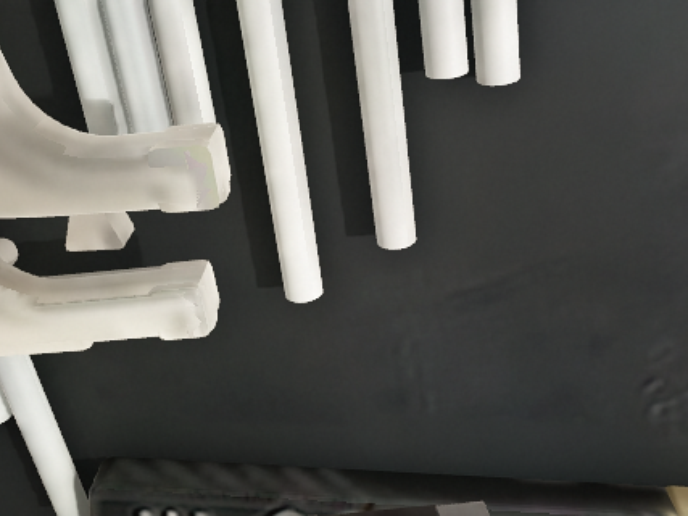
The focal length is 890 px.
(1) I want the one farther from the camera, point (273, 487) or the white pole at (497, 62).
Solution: Point (273, 487)
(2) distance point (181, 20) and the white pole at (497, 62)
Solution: 6.9 cm
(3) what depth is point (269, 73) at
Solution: 19.6 cm
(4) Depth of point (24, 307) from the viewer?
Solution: 19.9 cm
